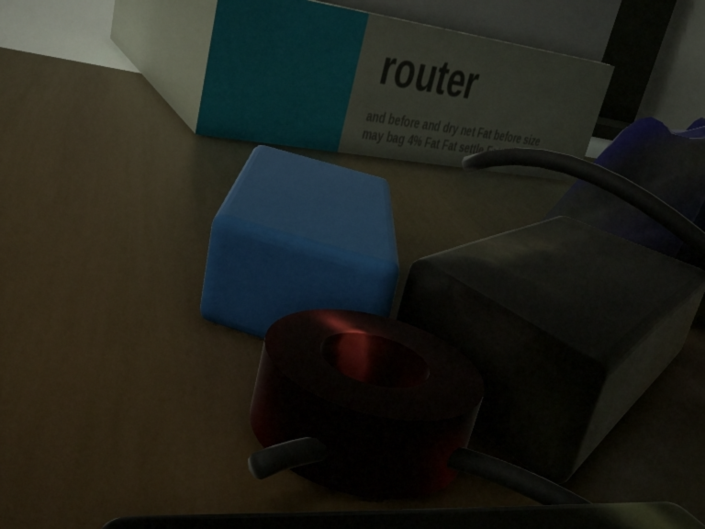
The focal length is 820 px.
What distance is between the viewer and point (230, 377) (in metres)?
0.192

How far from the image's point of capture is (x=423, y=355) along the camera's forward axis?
183 mm

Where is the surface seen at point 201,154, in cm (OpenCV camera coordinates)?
(-6.8, -4.9, 36.8)

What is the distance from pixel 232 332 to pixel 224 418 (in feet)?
0.134

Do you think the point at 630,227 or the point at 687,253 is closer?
the point at 687,253

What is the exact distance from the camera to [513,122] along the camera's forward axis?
1.549 ft

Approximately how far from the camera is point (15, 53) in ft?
1.578

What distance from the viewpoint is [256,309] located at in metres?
0.210

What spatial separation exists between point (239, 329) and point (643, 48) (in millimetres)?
652

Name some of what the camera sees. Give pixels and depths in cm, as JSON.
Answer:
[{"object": "small blue block", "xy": [332, 238], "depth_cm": 20.7}]

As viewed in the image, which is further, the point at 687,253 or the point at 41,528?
the point at 687,253

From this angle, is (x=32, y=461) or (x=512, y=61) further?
(x=512, y=61)

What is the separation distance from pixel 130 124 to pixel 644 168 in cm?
23.2

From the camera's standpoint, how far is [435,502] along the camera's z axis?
16.4cm

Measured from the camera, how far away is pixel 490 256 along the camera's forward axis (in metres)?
0.222

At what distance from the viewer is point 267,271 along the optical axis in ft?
0.675

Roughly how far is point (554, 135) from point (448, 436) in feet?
1.179

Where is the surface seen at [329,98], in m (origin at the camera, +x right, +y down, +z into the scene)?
(-0.012, -0.084, 0.420)
